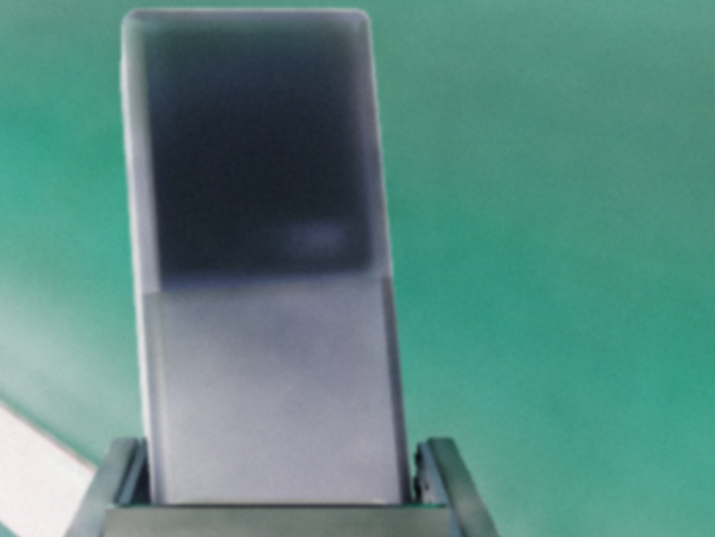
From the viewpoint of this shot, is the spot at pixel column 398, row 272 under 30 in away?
yes
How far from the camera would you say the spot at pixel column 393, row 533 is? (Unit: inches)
2.4 in
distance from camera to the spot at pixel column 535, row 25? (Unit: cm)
33.3 cm
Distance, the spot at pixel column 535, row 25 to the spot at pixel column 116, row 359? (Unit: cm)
23.3 cm
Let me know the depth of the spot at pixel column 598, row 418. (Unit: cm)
27.3 cm
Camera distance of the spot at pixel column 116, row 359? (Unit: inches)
13.7 in
